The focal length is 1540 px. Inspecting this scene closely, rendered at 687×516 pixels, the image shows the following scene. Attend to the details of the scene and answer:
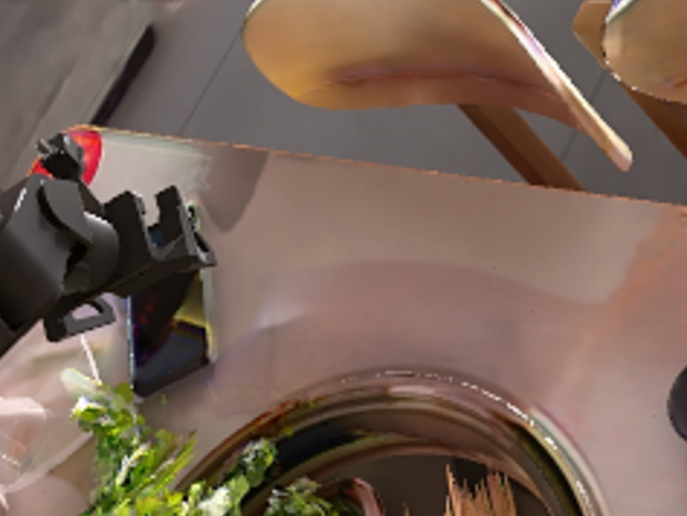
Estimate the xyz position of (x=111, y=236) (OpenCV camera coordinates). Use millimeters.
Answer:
(-173, -16, 1134)

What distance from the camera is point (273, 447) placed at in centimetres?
106.4

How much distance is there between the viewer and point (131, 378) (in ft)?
3.95

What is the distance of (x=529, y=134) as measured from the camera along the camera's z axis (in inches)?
58.86

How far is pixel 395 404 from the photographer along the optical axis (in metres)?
1.07

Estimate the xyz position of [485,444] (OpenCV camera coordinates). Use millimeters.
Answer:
(90, 121, 1031)

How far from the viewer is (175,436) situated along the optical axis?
1.12 m

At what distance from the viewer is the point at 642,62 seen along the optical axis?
1.10m

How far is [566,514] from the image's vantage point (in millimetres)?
937

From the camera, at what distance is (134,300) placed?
1.26 meters

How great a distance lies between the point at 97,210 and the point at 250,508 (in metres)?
0.25

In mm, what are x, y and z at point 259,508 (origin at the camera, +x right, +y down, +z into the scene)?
(-63, 184, 1143)

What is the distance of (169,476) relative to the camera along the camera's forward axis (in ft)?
3.51
